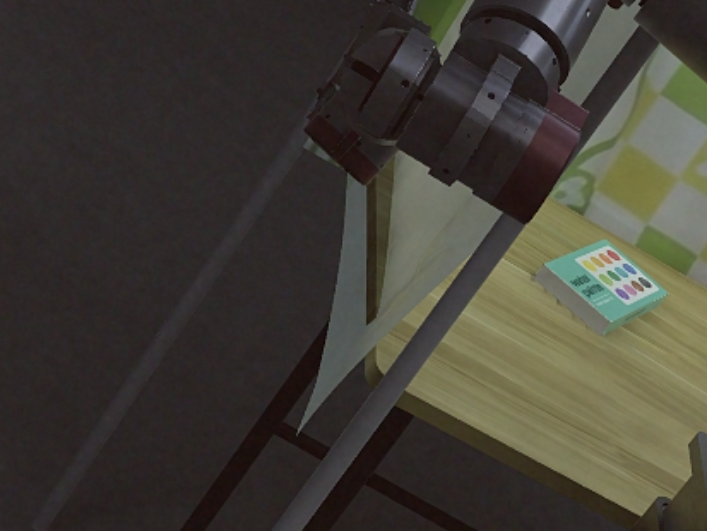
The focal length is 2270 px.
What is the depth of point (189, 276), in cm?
355.6
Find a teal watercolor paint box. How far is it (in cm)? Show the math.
Position in the image: (600, 273)
Edges: (566, 255), (636, 316)
Apparent span = √((636 − 566)² + (316 − 255)²) = 93 px
Physical span ≈ 9.8 cm
Depth = focal length × physical span / apparent span = 2270 × 9.8 / 93 = 239.2 cm
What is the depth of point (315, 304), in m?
3.743
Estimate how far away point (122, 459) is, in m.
3.040
